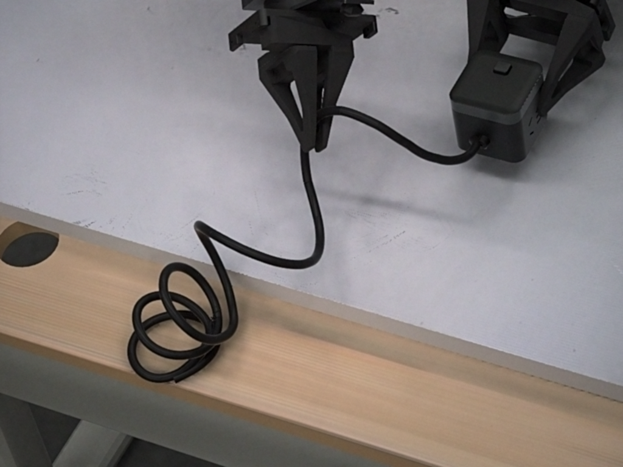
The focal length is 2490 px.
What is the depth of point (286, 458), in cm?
224.8
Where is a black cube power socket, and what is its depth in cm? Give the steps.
Pixel: (487, 84)
Opposite edges: (485, 156), (511, 55)
Size in the image = √((511 − 485)² + (156 − 55)²) = 104 px
Physical size ≈ 8.2 cm
Depth = focal length × physical size ÷ size in the image = 2490 × 8.2 ÷ 104 = 196.3 cm
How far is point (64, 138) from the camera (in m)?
2.089
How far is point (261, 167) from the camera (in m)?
2.035
